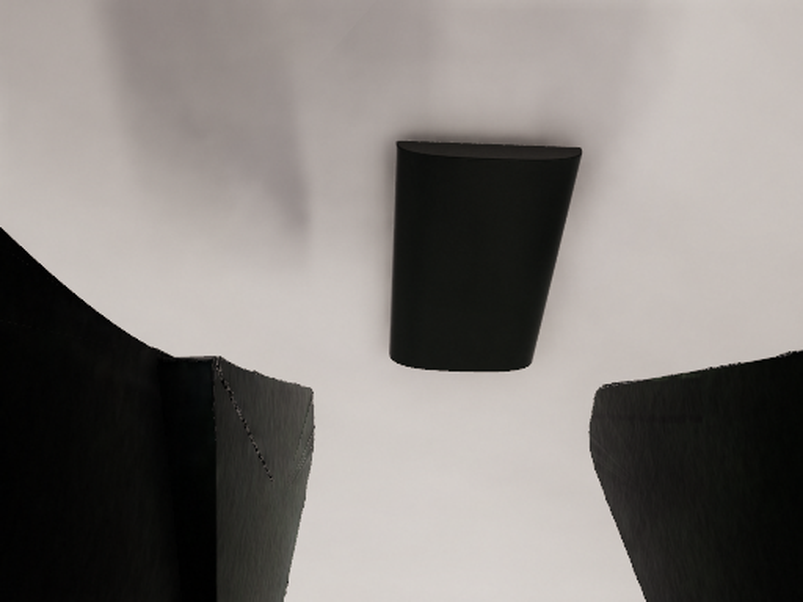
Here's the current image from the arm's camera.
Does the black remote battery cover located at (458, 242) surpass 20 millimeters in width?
Yes
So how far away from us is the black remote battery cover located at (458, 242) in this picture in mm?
Approximately 141 millimeters
